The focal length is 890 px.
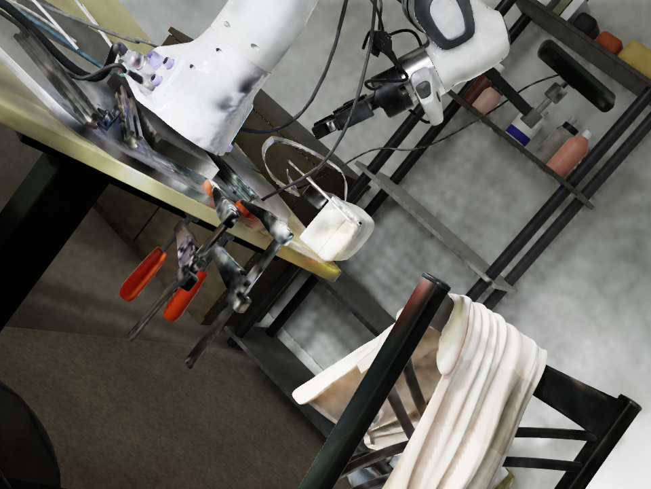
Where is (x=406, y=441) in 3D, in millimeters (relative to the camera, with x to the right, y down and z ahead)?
(98, 237, 1075)

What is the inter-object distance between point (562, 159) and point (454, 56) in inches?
52.58

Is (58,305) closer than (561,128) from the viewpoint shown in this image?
Yes

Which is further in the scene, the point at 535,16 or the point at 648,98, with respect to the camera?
the point at 535,16

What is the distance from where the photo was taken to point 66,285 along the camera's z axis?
2.558 m

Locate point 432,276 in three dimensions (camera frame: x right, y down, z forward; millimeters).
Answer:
(111, 33, 927)

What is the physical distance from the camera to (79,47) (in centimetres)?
151.2

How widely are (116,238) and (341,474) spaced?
231.8 centimetres

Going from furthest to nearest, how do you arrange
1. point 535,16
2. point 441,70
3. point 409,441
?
point 535,16, point 441,70, point 409,441

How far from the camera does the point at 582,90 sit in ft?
5.378

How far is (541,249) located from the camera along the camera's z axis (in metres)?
2.859

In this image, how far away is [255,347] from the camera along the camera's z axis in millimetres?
3038

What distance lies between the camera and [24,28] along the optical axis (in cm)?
121.2

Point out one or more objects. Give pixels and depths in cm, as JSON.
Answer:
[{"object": "pink bottle", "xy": [563, 168], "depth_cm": 267.3}, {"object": "black chair", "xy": [339, 451], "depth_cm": 93.9}, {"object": "grey cord", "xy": [74, 18], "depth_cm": 144.3}]

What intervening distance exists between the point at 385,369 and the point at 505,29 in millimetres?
721

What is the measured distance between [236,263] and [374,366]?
16.27 inches

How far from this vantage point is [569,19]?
8.915ft

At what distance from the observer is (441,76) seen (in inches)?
56.77
